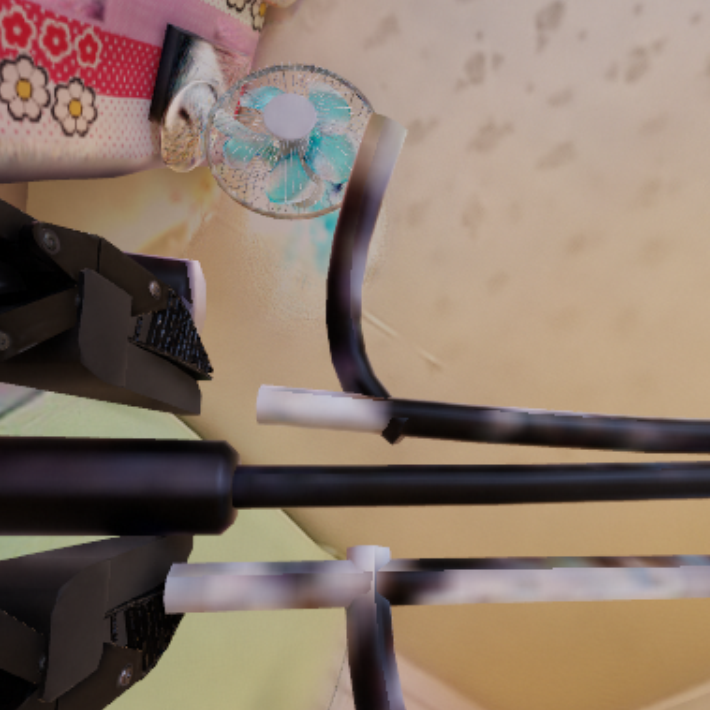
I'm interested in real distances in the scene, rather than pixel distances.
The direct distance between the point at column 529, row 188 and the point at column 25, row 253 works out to 1132 millimetres.
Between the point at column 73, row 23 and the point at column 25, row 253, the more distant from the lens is the point at column 73, row 23.
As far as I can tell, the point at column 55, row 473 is 141 millimetres from the camera.
